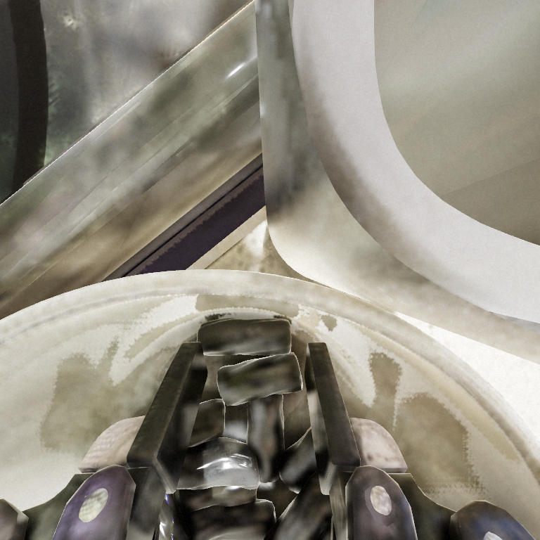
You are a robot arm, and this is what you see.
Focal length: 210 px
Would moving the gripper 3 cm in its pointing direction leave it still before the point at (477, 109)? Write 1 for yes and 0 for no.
0
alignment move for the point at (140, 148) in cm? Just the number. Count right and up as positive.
[-2.9, 7.5]
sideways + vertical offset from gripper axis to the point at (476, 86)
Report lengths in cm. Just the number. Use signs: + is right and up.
[6.5, 9.0]
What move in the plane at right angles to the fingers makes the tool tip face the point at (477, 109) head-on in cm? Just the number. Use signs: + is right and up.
[6.8, 8.5]
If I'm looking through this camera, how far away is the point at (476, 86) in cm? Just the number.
6.0
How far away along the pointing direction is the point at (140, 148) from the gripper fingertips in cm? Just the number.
0.5
